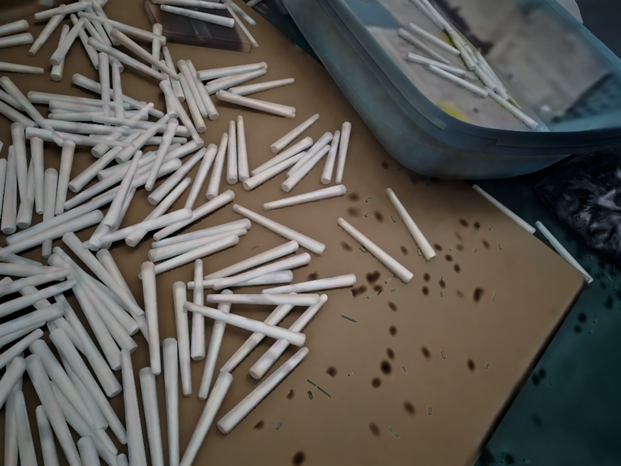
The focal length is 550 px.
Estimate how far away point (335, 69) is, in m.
0.381
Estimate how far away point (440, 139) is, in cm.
29.2
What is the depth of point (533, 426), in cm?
26.4
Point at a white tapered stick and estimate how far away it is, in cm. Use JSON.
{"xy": [262, 221], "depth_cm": 28.5}
